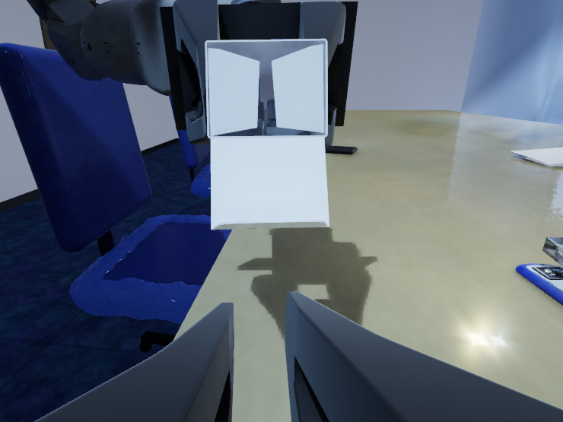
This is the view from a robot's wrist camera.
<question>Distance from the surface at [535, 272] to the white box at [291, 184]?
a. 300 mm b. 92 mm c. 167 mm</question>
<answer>a</answer>
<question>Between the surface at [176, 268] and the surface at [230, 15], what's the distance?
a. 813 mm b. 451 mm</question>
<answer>a</answer>
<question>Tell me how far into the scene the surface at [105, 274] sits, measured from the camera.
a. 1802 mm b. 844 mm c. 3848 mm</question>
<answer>b</answer>
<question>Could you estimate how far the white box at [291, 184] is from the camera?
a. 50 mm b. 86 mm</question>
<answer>b</answer>
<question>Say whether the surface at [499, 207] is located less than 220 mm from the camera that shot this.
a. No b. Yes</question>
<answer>a</answer>
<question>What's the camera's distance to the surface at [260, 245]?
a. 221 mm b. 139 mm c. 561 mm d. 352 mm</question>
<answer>d</answer>
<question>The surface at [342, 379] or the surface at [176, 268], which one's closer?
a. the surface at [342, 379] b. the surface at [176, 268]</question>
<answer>a</answer>
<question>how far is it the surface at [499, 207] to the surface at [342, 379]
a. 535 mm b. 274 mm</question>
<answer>a</answer>
